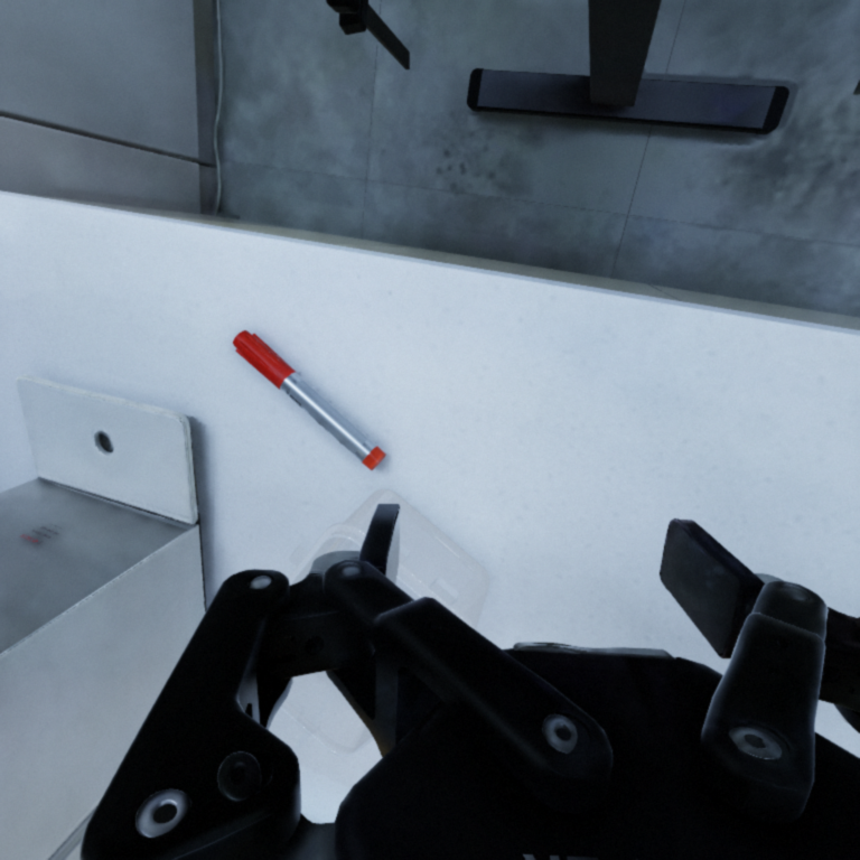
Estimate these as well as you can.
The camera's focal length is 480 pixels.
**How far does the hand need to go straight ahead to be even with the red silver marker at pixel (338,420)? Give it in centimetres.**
About 18.2 cm

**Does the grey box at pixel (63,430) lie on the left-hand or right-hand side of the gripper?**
Left

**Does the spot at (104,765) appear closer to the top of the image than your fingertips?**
No

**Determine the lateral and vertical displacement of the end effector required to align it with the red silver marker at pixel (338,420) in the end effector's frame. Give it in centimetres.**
Left: 10.1 cm and down: 1.1 cm

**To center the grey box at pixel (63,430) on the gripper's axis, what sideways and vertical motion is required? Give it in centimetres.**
Left: 35.9 cm and down: 3.9 cm

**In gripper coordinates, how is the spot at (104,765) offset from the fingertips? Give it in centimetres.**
Left: 29.0 cm, down: 28.0 cm and forward: 13.8 cm

